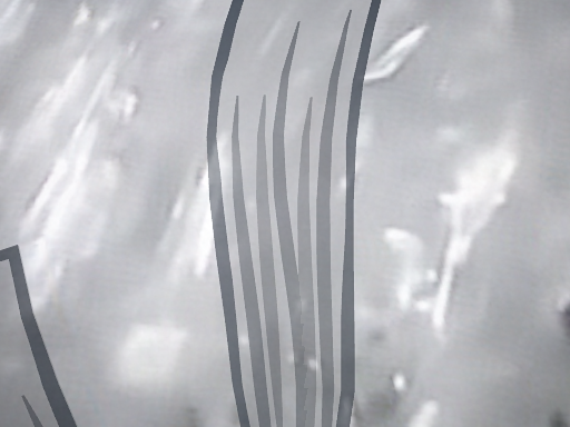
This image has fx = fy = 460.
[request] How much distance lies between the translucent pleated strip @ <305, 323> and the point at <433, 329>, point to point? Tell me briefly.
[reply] Around 2.9 centimetres.
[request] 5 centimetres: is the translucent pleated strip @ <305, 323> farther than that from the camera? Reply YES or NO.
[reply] YES
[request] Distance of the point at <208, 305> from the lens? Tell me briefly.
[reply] Looks like 10.3 centimetres.
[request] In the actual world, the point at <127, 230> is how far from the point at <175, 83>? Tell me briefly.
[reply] Straight line: 3.7 centimetres.
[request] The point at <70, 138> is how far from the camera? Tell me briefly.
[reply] The point at <70, 138> sits about 11.2 centimetres away.
